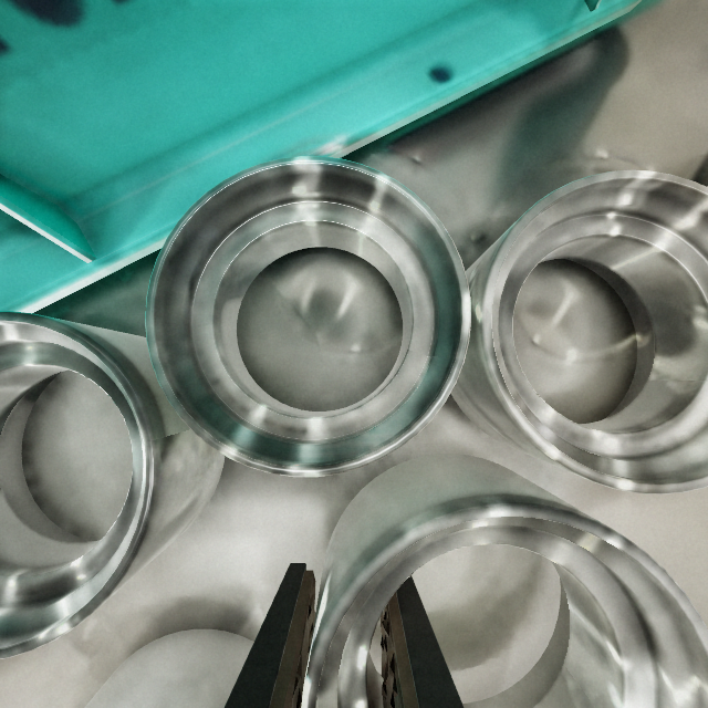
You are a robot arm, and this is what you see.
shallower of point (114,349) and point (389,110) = point (114,349)
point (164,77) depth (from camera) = 6.9 cm
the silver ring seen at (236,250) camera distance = 8.2 cm
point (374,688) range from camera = 7.0 cm
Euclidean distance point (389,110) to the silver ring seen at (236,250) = 6.4 cm
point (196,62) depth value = 6.9 cm
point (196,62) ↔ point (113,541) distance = 11.1 cm
